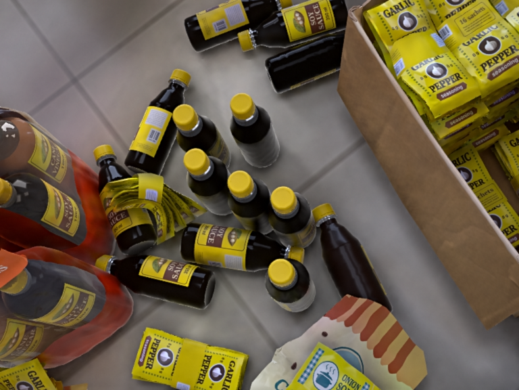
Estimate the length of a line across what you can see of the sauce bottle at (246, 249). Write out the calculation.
True size ≈ 15.5 cm
Opposite edges: (180, 240), (288, 256)
Size in the image = √((288 - 180)² + (256 - 240)²) = 109 px
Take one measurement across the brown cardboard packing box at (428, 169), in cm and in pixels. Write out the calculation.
True size ≈ 39.4 cm
Opposite edges: (347, 18), (507, 317)
Size in the image = √((507 - 347)² + (317 - 18)²) = 339 px
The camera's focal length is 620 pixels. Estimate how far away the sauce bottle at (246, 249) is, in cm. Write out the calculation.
Distance = focal length · true size / size in the image = 620 · 15.5 / 109 = 88.2 cm
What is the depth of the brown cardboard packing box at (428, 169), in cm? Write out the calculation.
Distance = focal length · true size / size in the image = 620 · 39.4 / 339 = 72.1 cm
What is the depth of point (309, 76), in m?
0.950
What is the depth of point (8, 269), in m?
0.650
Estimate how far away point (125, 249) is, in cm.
90.5
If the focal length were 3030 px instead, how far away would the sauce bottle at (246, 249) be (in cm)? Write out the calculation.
Distance = focal length · true size / size in the image = 3030 · 15.5 / 109 = 430.9 cm
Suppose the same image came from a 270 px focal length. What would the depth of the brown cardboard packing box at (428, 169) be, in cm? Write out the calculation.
Distance = focal length · true size / size in the image = 270 · 39.4 / 339 = 31.4 cm
